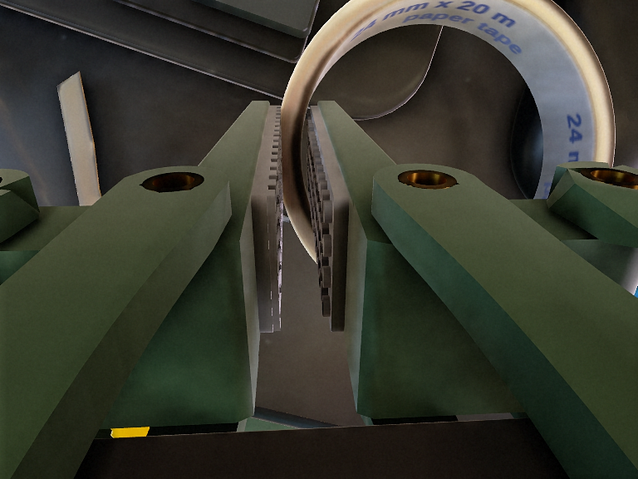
| 3D distance between the spot at pixel (299, 362) and the yellow utility knife located at (76, 117) | 14.3cm |
| distance camera to the yellow utility knife located at (76, 117) | 18.0cm |
| range delta the spot at pixel (42, 71) minus the spot at pixel (475, 190) | 14.0cm |
| front-most of the spot at pixel (296, 246), the spot at pixel (267, 42) | the spot at pixel (267, 42) |
| estimated depth of the spot at pixel (299, 362) | 20.9cm |
| camera-to-spot at pixel (130, 118) distance | 18.8cm |
